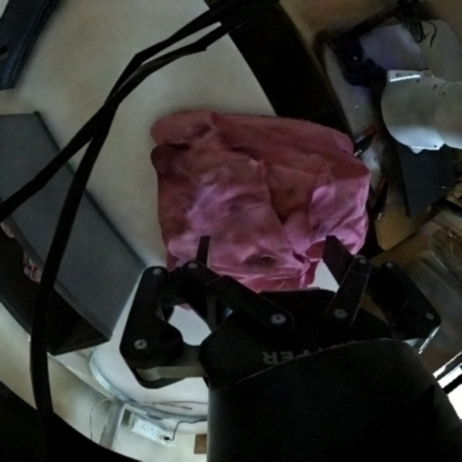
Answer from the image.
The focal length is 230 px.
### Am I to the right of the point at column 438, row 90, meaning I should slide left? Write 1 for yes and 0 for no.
0

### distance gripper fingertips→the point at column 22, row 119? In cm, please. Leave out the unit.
32.5

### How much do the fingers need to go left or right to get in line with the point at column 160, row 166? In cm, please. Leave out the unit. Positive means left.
8.2

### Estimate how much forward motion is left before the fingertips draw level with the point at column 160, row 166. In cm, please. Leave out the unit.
0.9

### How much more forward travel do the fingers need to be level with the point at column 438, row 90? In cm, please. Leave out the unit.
10.2

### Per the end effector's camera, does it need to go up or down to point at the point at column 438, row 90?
up

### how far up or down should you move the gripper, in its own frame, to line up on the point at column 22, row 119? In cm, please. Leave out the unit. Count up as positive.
13.6

